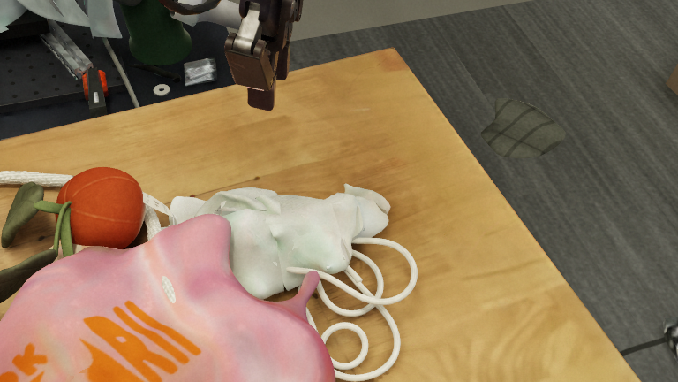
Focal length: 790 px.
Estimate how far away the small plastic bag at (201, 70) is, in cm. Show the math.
True size ≈ 4.3 cm
Endpoints: (184, 74), (216, 68)
Apparent size = √((216 - 184)² + (74 - 68)²) = 33 px
Depth = focal length · true size / apparent size = 790 · 4.3 / 33 = 102.9 cm
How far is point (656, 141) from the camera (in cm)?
215.0
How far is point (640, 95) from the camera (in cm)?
227.0
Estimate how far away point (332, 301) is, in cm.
71.2
